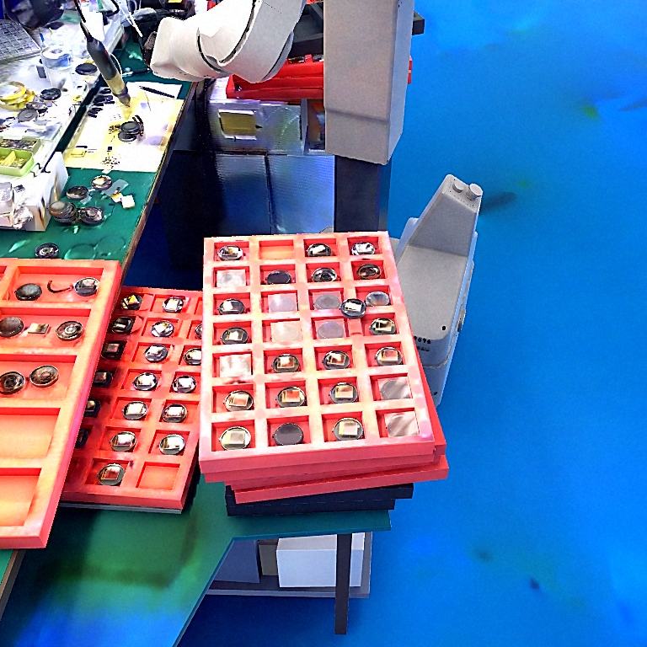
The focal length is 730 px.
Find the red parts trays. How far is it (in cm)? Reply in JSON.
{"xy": [365, 347], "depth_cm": 121.3}
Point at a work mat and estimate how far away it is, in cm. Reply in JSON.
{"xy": [89, 133], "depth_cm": 172.8}
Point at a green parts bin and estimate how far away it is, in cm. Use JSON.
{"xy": [2, 157], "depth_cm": 150.6}
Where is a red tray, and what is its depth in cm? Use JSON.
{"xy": [167, 483], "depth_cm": 123.5}
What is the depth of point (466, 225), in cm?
183.6
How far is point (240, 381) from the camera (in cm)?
113.6
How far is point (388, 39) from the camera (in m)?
1.50
